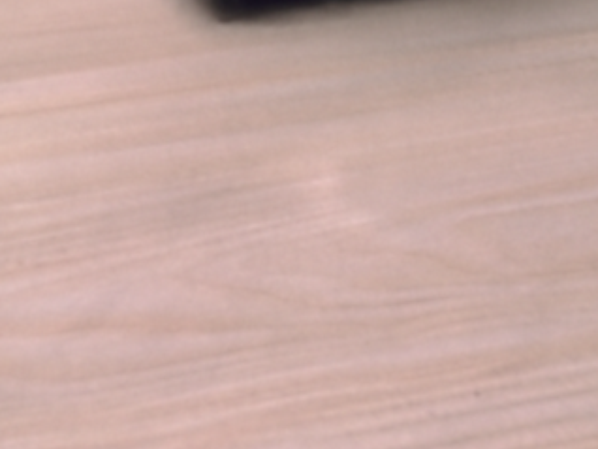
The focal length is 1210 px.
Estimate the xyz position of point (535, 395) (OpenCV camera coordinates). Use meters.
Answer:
(0.045, 0.033, 0.236)

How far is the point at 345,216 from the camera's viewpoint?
297 millimetres

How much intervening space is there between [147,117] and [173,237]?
0.07 metres

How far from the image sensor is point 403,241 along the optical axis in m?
0.29

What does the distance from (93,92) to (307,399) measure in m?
0.16

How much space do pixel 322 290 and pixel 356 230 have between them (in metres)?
0.03

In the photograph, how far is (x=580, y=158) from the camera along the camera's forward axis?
12.78 inches

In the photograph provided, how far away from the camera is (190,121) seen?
34.6 cm

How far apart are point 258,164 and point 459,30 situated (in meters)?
0.11

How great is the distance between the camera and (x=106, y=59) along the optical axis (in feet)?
1.27

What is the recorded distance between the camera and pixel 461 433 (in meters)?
0.23

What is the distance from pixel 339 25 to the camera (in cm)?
41.1

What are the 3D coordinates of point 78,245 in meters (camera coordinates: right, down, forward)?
(-0.052, 0.005, 0.285)

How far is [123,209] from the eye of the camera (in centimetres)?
30.0

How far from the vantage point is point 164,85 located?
368mm

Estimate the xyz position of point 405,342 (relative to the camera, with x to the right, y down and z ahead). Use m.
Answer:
(0.022, 0.024, 0.251)
